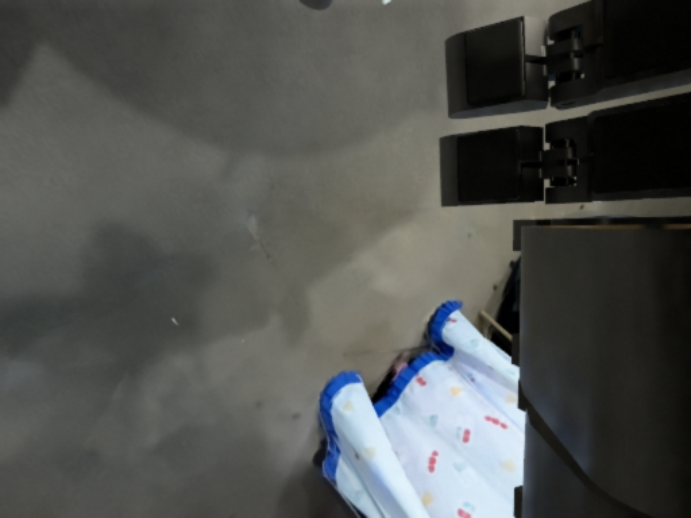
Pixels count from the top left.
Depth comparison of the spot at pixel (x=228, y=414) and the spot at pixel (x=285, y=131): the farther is the spot at pixel (x=228, y=414).
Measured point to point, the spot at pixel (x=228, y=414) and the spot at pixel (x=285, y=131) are 87.1 cm apart.
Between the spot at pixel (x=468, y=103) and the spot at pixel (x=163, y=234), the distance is 104.6 cm.
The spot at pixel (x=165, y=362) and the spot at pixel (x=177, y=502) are 51.6 cm apart.
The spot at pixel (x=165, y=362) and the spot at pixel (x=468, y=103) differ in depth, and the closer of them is the spot at pixel (x=468, y=103).
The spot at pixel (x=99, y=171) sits 94.2 cm from the camera.
